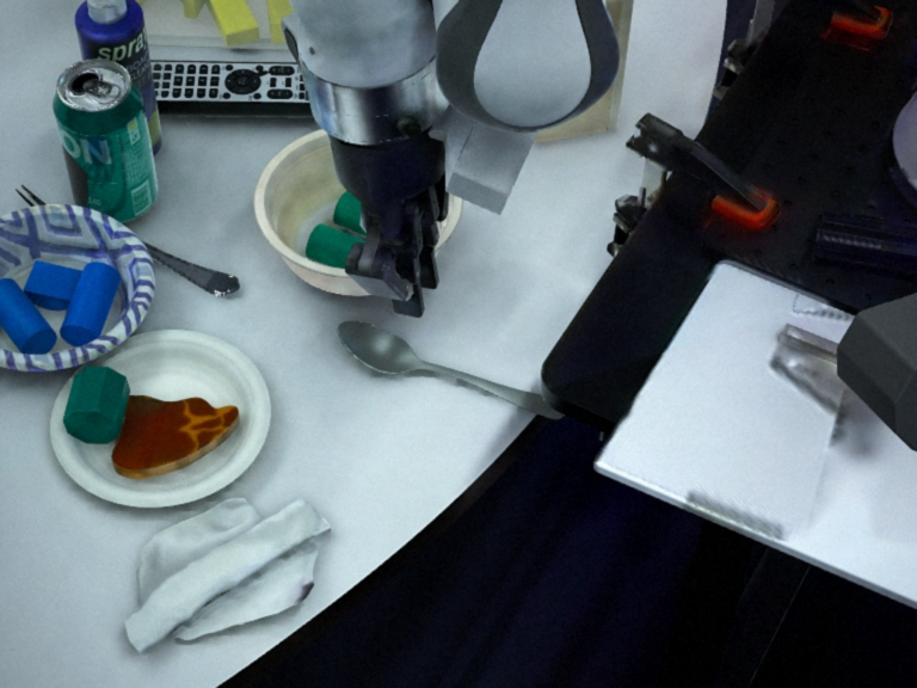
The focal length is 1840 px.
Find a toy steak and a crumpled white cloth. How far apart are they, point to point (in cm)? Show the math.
Toy steak: at (173, 429), depth: about 128.1 cm
Crumpled white cloth: at (173, 559), depth: about 122.7 cm
Gap across the image: about 8.5 cm
Depth gap = 128.1 - 122.7 = 5.4 cm
Distance = sqrt(gap across the image^2 + depth gap^2) = sqrt(8.5^2 + 5.4^2) = 10.1 cm
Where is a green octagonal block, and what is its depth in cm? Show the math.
Position in the image: (93, 413)
Edges: (87, 443), (106, 366)
Apparent span = sqrt((106 - 87)^2 + (443 - 366)^2) = 79 px
Actual span: about 5.5 cm
Depth = focal length * actual span / apparent span = 1840 * 5.5 / 79 = 128.1 cm
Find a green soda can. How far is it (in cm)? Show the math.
Position in the image: (105, 124)
Edges: (87, 59), (124, 222)
Apparent span = sqrt((124 - 87)^2 + (222 - 59)^2) = 167 px
Actual span: about 12.7 cm
Depth = focal length * actual span / apparent span = 1840 * 12.7 / 167 = 139.9 cm
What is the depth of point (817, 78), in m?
1.314
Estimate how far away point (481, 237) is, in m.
1.419
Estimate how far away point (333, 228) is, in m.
1.380
